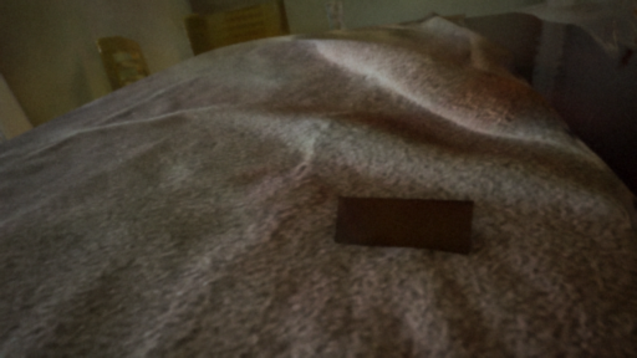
nearer of pixel [622, 192] and pixel [398, 335]: pixel [398, 335]
farther from lens, pixel [441, 270] or pixel [462, 117]: pixel [462, 117]
estimated depth of pixel [91, 303]: 16.8 cm
pixel [31, 210] range from camera: 25.4 cm
pixel [132, 264] depth estimate: 18.8 cm
pixel [462, 117]–pixel [31, 210] distance: 31.0 cm
